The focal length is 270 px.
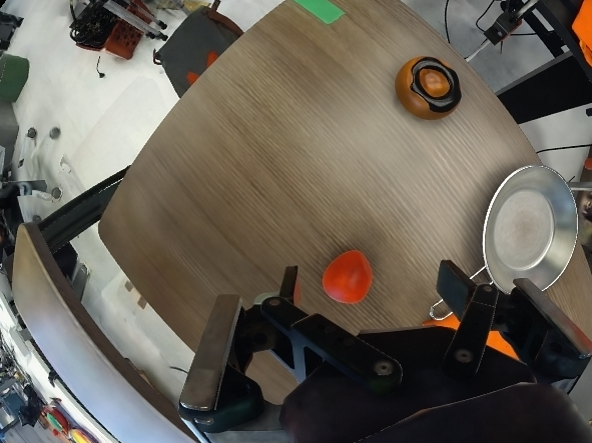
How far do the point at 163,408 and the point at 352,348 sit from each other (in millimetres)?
188

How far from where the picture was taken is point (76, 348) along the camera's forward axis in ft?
0.553

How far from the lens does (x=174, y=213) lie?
0.273 meters

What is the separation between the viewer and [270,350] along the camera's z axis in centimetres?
11.3

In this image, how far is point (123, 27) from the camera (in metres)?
0.826

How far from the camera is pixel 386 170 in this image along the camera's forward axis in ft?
0.758

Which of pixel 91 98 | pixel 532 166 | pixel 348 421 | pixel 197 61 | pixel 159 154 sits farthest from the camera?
pixel 91 98

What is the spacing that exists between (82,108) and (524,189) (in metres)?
1.788

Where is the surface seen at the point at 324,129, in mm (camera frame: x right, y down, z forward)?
(24, -84, 236)

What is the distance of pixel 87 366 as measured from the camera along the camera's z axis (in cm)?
17.0

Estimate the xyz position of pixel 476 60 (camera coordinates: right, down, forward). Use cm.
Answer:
(68.0, -64.6, 76.0)

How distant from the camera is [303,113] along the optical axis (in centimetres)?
23.7

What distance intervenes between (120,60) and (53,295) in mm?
1416

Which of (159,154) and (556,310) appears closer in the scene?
(556,310)

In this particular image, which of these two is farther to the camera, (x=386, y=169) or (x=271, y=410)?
(x=386, y=169)

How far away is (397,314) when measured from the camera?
24.7 centimetres

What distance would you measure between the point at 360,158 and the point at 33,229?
0.313 metres
